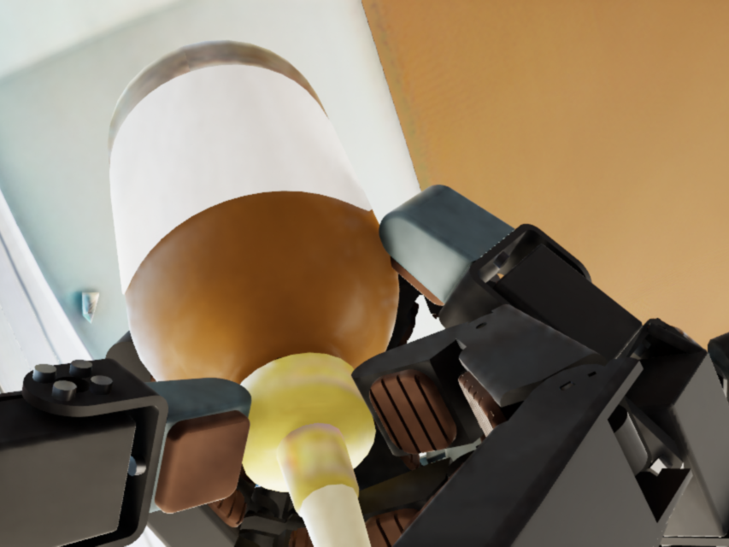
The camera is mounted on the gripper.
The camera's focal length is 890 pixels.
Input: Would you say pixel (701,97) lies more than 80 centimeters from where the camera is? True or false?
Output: False.
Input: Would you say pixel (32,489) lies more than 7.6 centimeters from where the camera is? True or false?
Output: True.
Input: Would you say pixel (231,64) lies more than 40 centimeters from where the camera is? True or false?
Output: False.
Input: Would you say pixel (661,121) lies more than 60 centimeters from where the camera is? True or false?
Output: False.
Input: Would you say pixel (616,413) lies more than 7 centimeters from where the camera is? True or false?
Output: True.
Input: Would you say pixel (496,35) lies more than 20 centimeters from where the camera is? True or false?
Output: True.
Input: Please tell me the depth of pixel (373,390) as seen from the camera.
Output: 18.0 centimeters.
